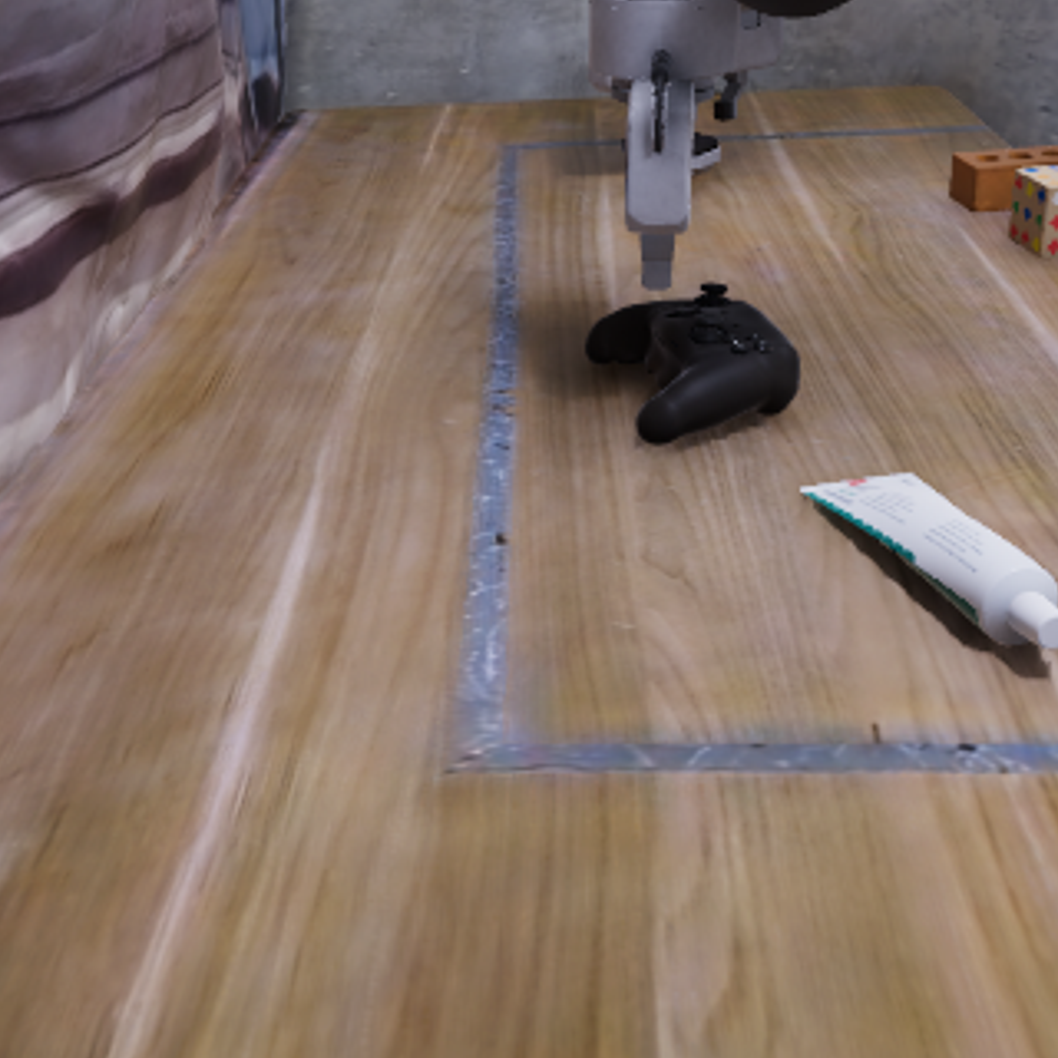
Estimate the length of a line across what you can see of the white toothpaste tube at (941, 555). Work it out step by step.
Real size ≈ 3.6 cm
Endpoints: (924, 578), (970, 519)
Size in the image = √((970 − 924)² + (578 − 519)²) = 75 px
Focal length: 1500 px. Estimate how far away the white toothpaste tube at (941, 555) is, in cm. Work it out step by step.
Depth = focal length × real size / size in the image = 1500 × 3.6 / 75 = 72.0 cm
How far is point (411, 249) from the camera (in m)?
1.23
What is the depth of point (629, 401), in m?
0.92
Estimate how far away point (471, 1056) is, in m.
0.46
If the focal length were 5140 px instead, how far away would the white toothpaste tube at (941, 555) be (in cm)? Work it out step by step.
Depth = focal length × real size / size in the image = 5140 × 3.6 / 75 = 246.7 cm
